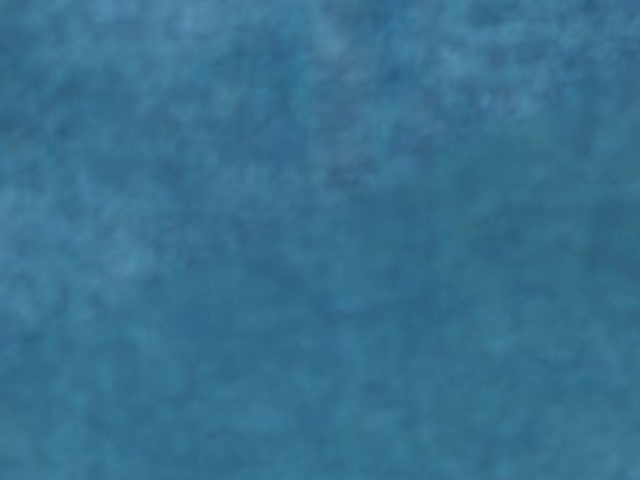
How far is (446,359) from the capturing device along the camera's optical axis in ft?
1.62

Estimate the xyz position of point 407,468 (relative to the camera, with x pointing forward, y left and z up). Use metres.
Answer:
(0.519, -0.037, -0.096)

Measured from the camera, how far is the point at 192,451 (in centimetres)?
52.1

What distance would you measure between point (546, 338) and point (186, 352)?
0.14 m

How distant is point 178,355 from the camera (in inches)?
19.71

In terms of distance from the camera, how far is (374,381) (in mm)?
501

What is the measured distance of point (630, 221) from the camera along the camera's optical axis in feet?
1.52

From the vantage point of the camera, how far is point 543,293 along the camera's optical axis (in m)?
0.48

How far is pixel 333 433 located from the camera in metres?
0.51

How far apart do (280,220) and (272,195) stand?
1.1 centimetres

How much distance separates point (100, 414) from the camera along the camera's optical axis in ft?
1.69

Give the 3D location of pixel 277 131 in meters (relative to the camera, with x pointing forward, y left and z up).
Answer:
(0.455, 0.016, 0.040)

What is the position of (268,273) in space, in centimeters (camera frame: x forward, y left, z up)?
(48.1, 2.0, -1.3)

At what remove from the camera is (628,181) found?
455mm

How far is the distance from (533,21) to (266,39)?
0.09 metres
